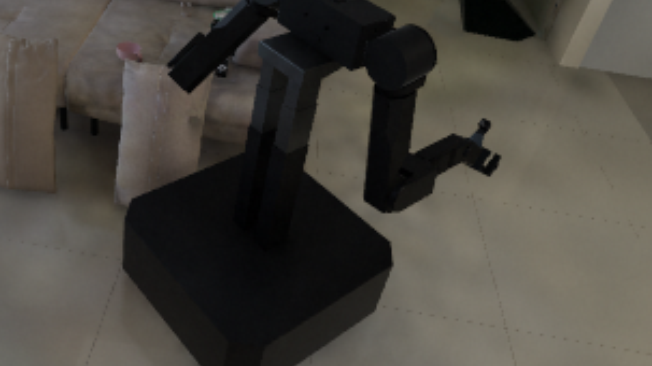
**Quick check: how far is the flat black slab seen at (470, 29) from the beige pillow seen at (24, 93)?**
approximately 8.4 feet

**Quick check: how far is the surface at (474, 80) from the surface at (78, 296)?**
approximately 7.2 feet

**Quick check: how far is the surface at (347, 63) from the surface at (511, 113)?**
approximately 6.0 feet

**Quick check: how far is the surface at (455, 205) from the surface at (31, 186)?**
approximately 5.0 feet

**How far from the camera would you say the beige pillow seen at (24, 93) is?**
approximately 6.5 feet

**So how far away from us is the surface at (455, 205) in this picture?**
approximately 8.4 feet

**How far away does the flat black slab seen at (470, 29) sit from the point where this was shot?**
approximately 12.3 feet

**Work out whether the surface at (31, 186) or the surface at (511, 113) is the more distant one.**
the surface at (511, 113)

